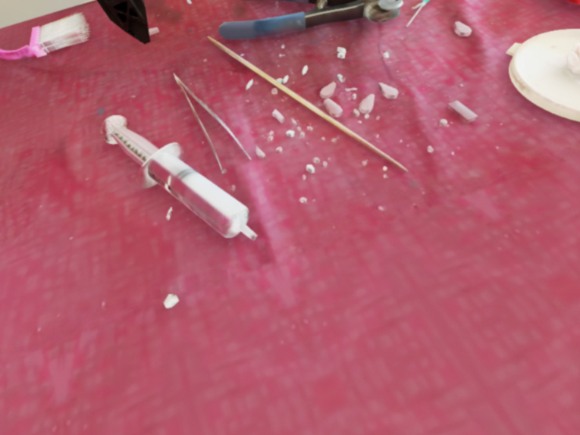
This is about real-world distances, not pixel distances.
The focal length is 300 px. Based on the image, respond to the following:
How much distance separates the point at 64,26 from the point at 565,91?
1.555ft

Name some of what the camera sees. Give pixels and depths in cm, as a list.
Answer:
- wooden skewer (350,132): 21.4 cm
- brush (45,39): 29.2 cm
- large syringe (200,197): 17.3 cm

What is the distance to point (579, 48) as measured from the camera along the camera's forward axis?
0.725 ft

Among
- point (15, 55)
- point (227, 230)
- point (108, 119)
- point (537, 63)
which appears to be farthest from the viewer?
point (15, 55)

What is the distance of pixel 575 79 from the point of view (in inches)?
8.82

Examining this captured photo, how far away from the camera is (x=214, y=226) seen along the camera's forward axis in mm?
172

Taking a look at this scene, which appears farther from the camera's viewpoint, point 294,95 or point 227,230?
point 294,95

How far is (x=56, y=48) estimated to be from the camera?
29.7 cm

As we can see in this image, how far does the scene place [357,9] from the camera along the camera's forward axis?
0.891 feet

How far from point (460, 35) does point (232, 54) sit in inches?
7.87

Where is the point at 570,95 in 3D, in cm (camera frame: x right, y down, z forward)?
(19.0, -8.6, 21.8)

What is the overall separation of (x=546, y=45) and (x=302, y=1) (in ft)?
0.708

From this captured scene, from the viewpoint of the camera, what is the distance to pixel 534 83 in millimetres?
225

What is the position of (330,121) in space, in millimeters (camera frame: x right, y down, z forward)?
(29, -73, 221)

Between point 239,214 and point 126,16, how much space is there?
17.9 cm

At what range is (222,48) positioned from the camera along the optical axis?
0.273 meters

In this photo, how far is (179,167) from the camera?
0.185 meters

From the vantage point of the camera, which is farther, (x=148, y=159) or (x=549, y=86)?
(x=549, y=86)
